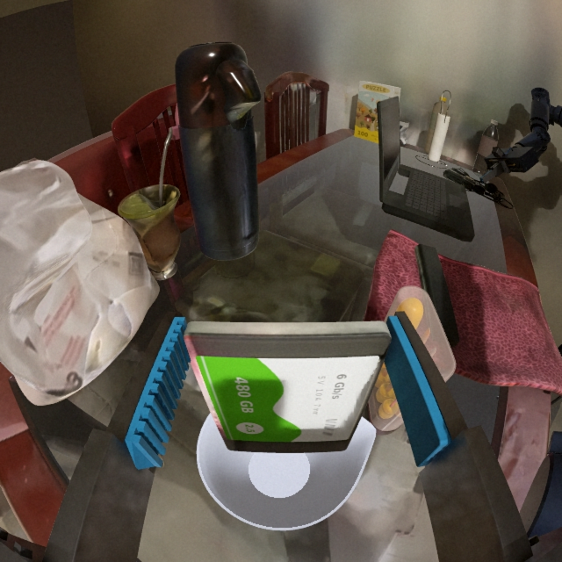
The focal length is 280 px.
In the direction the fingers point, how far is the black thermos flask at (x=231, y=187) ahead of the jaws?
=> About 319 millimetres, forward only.
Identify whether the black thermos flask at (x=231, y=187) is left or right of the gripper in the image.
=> Left for the black thermos flask at (x=231, y=187).
